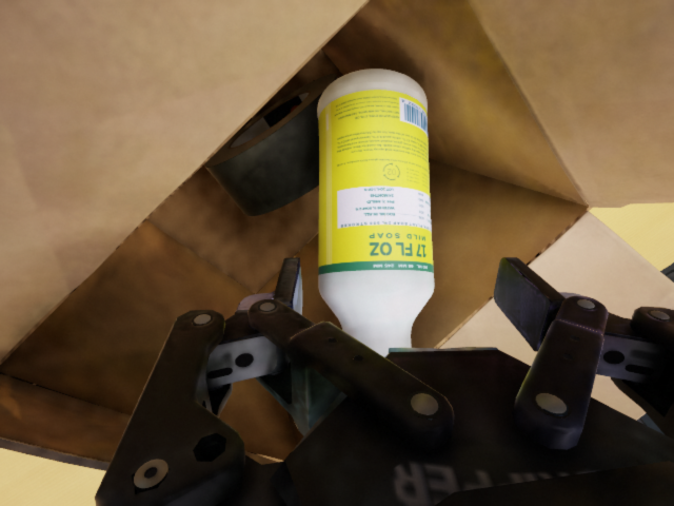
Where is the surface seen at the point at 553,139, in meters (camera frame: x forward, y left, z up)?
(0.177, -0.105, 0.055)

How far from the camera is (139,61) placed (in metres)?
0.100

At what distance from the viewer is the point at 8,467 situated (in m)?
0.421

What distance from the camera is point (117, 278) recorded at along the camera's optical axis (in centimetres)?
24.9

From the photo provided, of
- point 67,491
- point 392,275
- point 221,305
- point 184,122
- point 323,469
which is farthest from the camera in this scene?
point 67,491

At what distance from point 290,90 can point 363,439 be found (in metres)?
0.340

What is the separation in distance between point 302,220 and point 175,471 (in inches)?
13.74

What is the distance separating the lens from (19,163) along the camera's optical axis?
0.101 meters

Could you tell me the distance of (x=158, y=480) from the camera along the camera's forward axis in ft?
0.204

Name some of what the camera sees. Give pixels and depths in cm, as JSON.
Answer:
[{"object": "spray bottle", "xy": [387, 230], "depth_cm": 18.9}]

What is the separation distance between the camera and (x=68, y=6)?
8.4 cm

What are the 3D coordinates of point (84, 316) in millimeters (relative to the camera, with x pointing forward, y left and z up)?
(201, 138, -35)

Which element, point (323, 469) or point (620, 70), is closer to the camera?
point (323, 469)

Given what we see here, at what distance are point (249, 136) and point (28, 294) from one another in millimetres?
230

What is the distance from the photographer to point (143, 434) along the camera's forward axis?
0.071 metres

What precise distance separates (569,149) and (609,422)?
0.142 metres

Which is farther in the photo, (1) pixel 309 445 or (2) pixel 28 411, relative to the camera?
(2) pixel 28 411

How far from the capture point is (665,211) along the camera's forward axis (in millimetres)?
592
